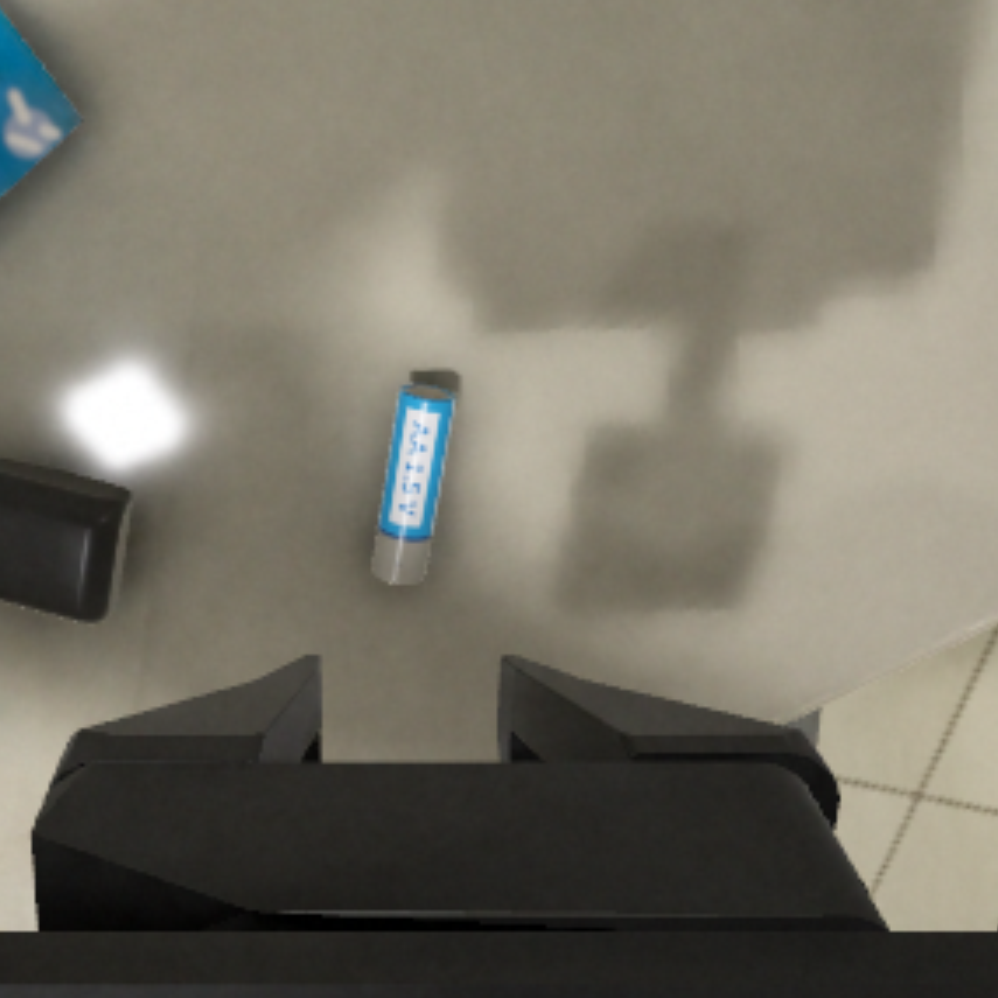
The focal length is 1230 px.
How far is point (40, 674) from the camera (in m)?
0.340
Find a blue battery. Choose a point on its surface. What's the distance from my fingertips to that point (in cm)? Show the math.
Where the fingertips would meet: at (410, 693), depth: about 19.5 cm
Blue battery: at (418, 446), depth: about 29.7 cm
Forward = object depth - fingertip depth = 29.7 - 19.5 = 10.2 cm
Right of the fingertips: about 0.6 cm
Down from the fingertips: about -4.8 cm
Total distance = sqrt(forward^2 + right^2 + down^2) = sqrt(10.2^2 + 0.6^2 + (-4.8)^2) = 11.3 cm
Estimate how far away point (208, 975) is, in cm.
8.9
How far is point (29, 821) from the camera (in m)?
0.359
